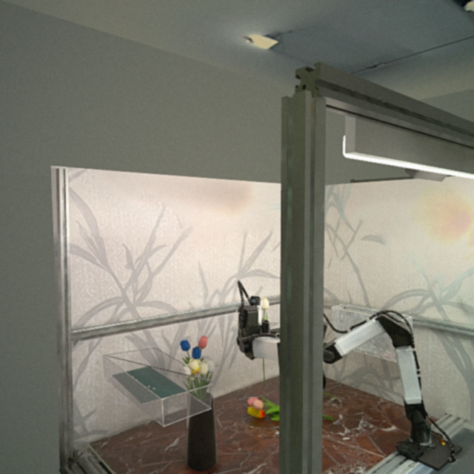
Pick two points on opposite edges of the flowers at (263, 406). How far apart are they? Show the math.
Actual size ≈ 7.4 cm
Edge pixels: (262, 418), (264, 398)
Size in the image = √((264 − 262)² + (418 − 398)²) = 20 px
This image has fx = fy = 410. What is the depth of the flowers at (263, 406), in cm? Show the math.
Distance from the camera = focal length × actual size ÷ size in the image = 410 × 7.4 ÷ 20 = 151.7 cm
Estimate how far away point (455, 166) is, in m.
0.87
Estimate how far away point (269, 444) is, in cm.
141.4
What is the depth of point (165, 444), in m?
1.41
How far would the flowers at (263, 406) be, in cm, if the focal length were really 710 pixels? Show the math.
Distance from the camera = focal length × actual size ÷ size in the image = 710 × 7.4 ÷ 20 = 262.7 cm
